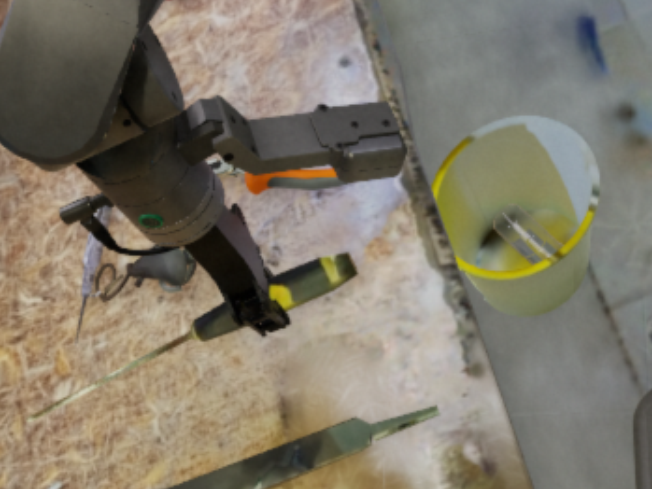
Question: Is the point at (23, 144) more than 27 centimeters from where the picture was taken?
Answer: Yes.

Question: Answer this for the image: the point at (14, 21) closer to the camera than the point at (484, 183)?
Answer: Yes.

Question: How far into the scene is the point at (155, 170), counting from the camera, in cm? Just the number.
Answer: 55.6

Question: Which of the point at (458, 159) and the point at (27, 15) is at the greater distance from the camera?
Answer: point at (458, 159)

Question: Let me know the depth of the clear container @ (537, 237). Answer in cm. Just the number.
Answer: 175.3

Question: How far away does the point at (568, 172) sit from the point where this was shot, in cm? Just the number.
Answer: 170.0

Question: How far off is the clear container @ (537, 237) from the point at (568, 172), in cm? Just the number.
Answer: 13.0

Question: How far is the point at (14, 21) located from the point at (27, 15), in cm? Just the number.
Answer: 0.6

